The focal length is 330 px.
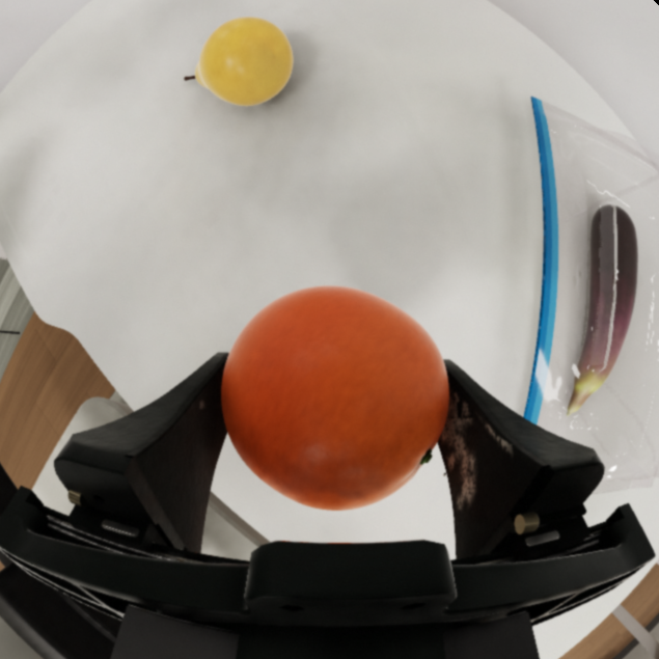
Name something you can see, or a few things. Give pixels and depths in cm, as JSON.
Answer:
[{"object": "round orange-red fruit", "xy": [311, 359], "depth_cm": 8.0}, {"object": "yellow fruit", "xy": [238, 61], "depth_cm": 16.0}, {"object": "clear zip bag", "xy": [640, 325], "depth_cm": 15.1}]

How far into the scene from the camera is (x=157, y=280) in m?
0.221

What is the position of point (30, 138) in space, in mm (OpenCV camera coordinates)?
(-332, -221, 217)

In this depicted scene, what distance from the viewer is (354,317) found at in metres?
0.087

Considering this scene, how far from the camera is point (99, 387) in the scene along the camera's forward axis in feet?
3.135

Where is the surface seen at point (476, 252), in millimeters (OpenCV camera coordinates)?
(109, -57, 223)

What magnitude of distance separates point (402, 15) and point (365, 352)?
358mm

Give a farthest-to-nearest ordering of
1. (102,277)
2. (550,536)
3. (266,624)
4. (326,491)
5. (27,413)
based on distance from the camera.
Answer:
(27,413) > (102,277) > (326,491) > (550,536) > (266,624)

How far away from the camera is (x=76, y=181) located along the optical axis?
0.219 meters

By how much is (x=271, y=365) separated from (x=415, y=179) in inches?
7.88

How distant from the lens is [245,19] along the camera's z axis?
150 millimetres

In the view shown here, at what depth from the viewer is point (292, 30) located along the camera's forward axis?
22.0 cm

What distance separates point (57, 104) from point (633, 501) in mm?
792

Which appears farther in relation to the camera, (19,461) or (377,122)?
(19,461)

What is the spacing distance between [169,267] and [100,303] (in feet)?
0.232

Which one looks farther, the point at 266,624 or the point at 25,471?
the point at 25,471

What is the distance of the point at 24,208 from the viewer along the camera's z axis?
218mm

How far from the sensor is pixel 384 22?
0.724 feet
